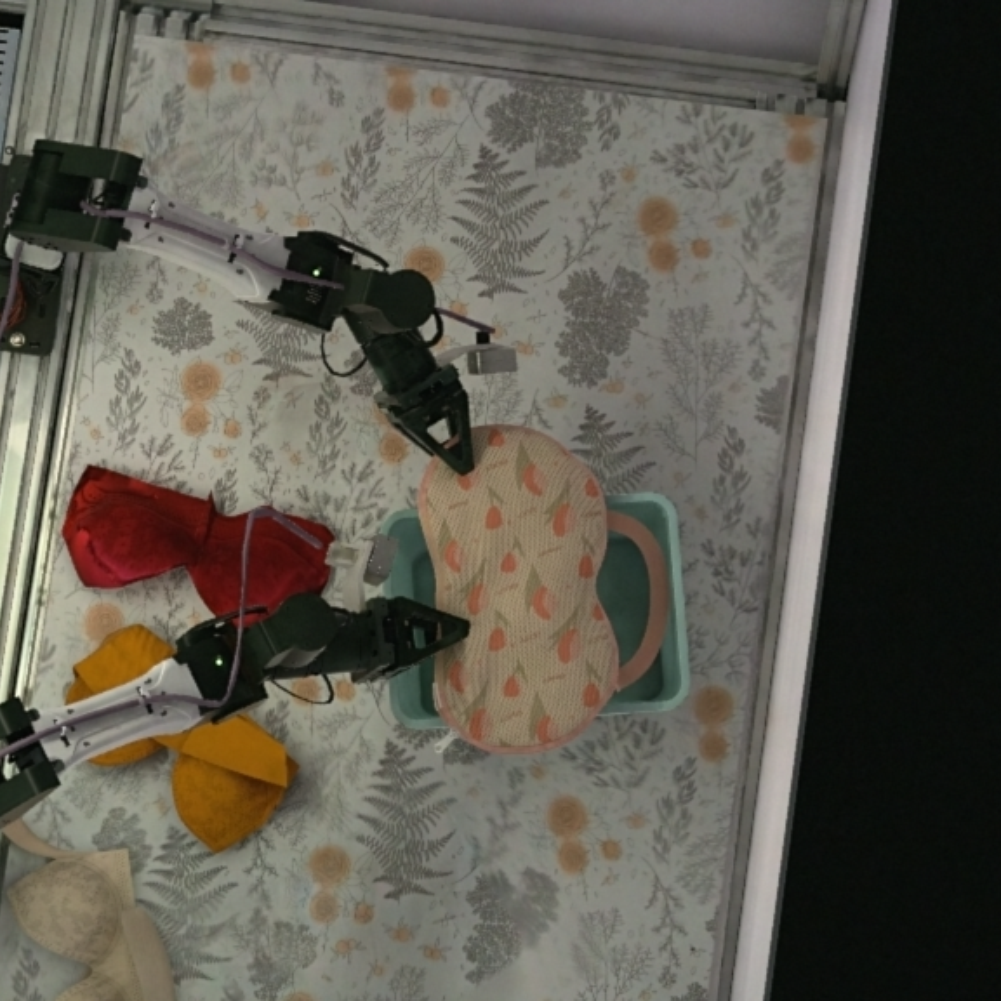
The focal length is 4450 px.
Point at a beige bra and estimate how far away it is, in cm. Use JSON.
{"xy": [127, 961], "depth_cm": 437.6}
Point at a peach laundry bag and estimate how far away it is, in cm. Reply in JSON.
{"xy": [560, 649], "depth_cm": 419.1}
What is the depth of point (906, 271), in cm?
520.6
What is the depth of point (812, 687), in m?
5.14
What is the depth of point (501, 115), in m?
4.48
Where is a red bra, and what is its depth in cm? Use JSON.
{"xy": [124, 517], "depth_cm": 439.8}
